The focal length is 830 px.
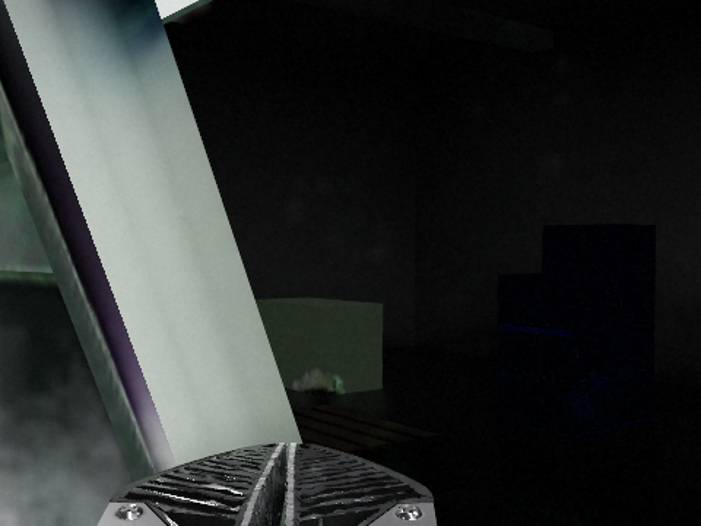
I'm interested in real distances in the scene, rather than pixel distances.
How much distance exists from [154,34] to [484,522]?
113.3 centimetres

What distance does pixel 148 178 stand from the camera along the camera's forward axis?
0.620 feet

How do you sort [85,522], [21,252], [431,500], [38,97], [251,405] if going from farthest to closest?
[85,522], [21,252], [251,405], [38,97], [431,500]

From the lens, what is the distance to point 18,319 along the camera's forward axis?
30.2 cm

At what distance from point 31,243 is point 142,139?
84 millimetres

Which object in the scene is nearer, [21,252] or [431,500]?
[431,500]

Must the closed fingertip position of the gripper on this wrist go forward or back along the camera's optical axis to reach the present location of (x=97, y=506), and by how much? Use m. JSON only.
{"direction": "forward", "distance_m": 0.115}

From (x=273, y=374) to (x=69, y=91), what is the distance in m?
0.079

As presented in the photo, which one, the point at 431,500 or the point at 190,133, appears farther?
the point at 190,133

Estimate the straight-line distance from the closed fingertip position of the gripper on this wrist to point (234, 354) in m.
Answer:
0.029

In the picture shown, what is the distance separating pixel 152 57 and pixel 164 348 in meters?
0.066

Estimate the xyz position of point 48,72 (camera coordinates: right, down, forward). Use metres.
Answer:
(-0.064, -0.040, 0.176)

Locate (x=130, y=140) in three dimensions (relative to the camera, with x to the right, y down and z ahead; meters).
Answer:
(-0.049, -0.027, 0.187)

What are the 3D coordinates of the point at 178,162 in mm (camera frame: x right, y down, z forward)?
(-39, -23, 188)

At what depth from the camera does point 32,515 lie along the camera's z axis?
428mm

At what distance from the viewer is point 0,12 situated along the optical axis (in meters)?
0.167

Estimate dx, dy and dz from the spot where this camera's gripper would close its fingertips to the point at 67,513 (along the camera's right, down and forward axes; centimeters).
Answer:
(-10.8, 6.1, 16.0)

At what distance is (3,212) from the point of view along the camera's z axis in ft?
0.866

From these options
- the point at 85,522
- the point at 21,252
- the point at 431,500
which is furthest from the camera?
the point at 85,522

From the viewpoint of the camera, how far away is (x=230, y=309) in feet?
0.644

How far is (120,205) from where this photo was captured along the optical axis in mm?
188

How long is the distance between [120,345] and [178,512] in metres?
0.049

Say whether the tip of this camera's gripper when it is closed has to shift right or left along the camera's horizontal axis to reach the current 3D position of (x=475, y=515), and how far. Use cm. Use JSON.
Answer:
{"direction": "right", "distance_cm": 19.9}

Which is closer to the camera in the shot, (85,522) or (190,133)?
(190,133)

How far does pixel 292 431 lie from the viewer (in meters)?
0.202

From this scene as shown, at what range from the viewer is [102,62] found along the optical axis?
0.600 feet
